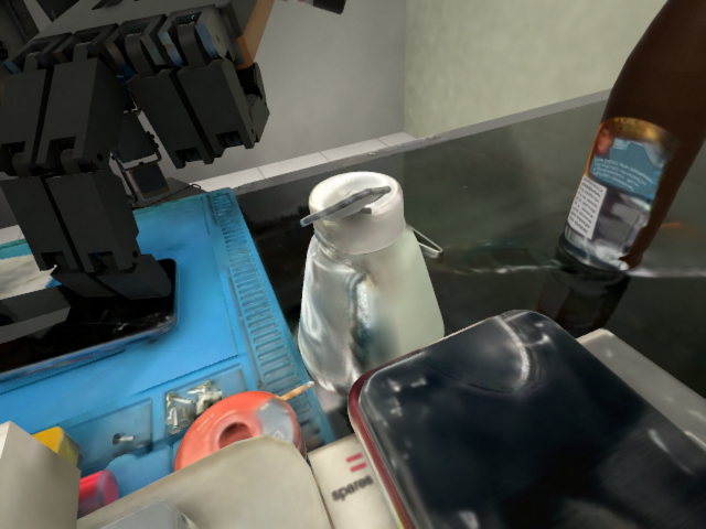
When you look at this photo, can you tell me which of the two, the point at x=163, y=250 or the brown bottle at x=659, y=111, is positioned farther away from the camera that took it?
the point at x=163, y=250
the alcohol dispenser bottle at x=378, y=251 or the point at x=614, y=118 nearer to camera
the alcohol dispenser bottle at x=378, y=251
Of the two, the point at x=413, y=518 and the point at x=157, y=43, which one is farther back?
the point at x=157, y=43
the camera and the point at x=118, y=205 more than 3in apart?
yes
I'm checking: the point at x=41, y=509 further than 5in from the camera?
no
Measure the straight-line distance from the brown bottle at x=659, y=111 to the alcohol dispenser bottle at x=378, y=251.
roughly 6.0in
